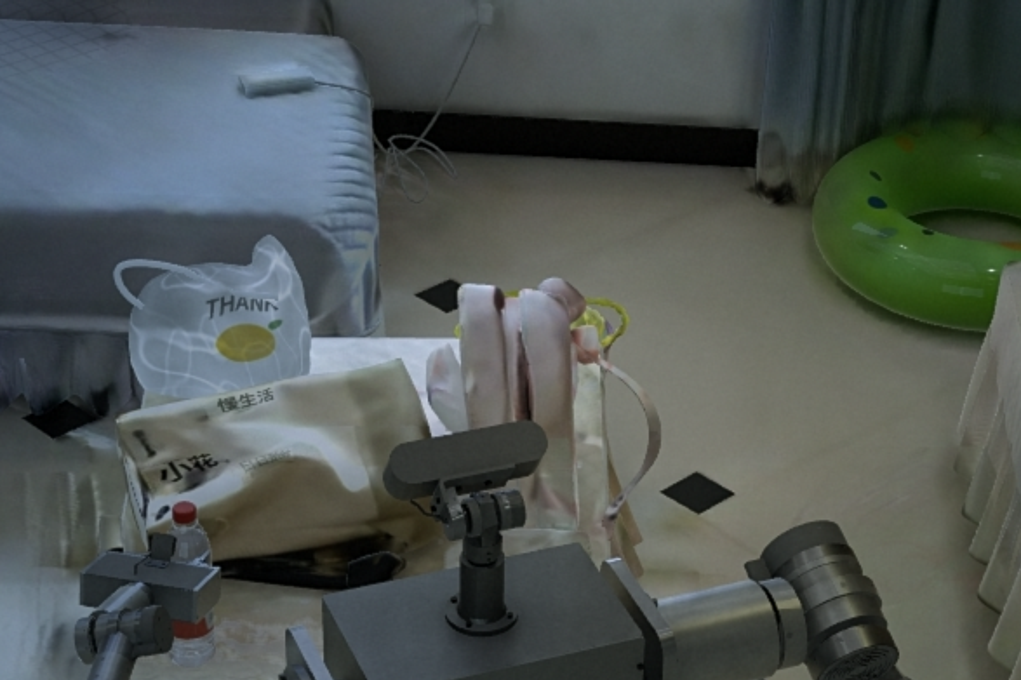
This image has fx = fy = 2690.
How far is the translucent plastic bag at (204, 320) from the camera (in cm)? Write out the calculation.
Real size ~ 26.6 cm
Opposite edges: (129, 336), (304, 301)
Apparent size = sqrt((304 - 129)**2 + (336 - 301)**2) = 178 px
Depth = focal length * real size / apparent size = 2690 * 26.6 / 178 = 402.0 cm
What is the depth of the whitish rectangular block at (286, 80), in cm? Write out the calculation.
Real size ~ 13.8 cm
Opposite edges: (240, 86), (314, 77)
Apparent size = sqrt((314 - 240)**2 + (86 - 77)**2) = 75 px
Depth = focal length * real size / apparent size = 2690 * 13.8 / 75 = 495.0 cm
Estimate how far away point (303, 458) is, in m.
3.715
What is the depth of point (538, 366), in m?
3.702
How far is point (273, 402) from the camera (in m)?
3.856
